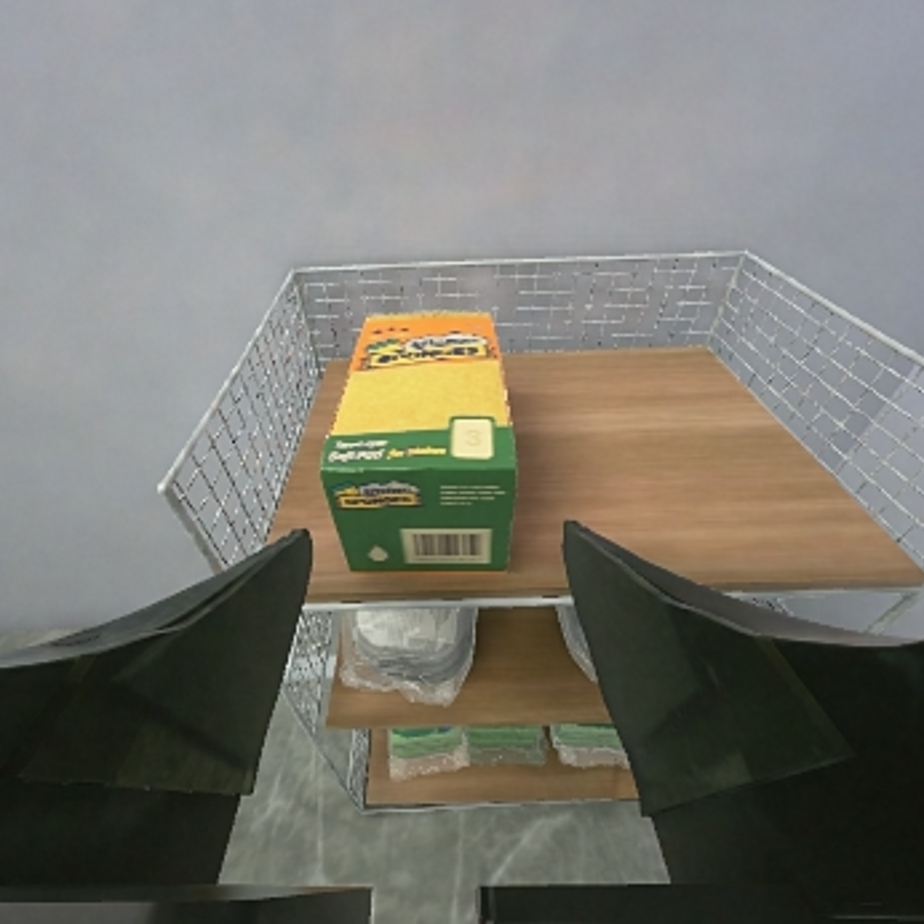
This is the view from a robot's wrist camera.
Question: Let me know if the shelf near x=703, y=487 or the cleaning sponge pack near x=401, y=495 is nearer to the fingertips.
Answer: cleaning sponge pack

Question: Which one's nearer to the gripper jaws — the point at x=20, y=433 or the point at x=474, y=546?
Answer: point at x=474, y=546

